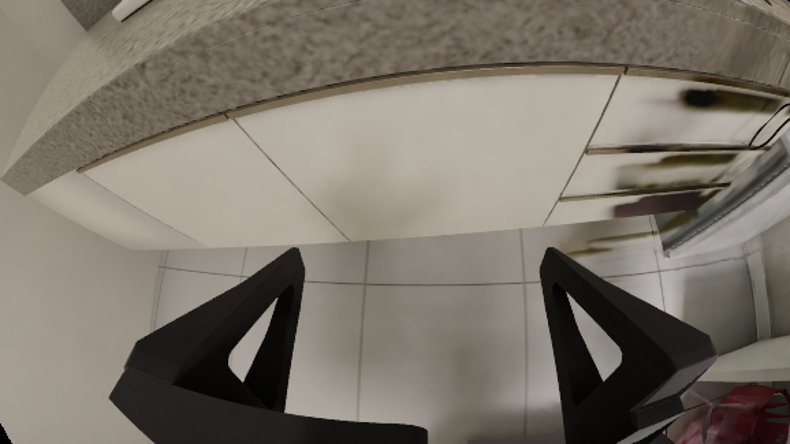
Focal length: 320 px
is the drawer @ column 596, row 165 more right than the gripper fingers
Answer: yes
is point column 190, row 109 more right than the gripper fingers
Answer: no
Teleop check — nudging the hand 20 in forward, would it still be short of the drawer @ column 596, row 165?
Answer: no
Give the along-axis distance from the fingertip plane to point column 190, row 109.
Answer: 0.184 m forward.
